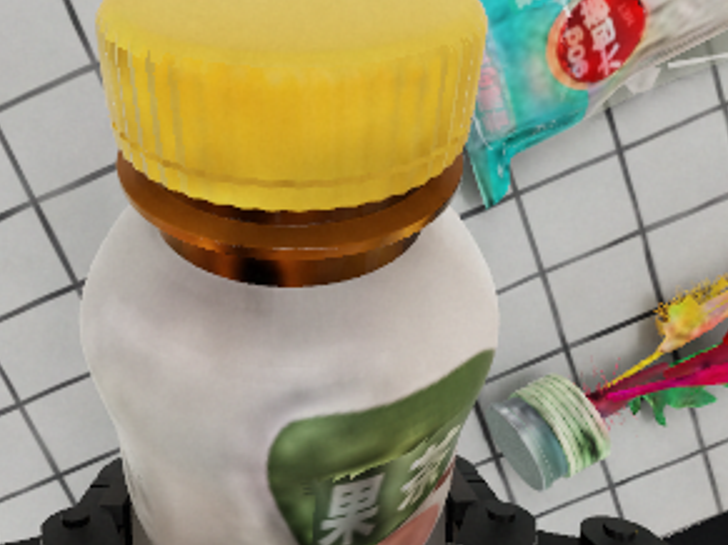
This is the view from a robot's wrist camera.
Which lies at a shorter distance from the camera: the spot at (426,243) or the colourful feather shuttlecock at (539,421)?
The spot at (426,243)
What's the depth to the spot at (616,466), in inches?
12 inches
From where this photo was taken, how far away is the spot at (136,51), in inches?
2 inches
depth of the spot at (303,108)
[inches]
2 inches
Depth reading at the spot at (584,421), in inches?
9 inches
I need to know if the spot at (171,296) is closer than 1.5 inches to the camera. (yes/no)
No
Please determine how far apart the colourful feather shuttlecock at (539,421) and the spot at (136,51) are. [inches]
9 inches
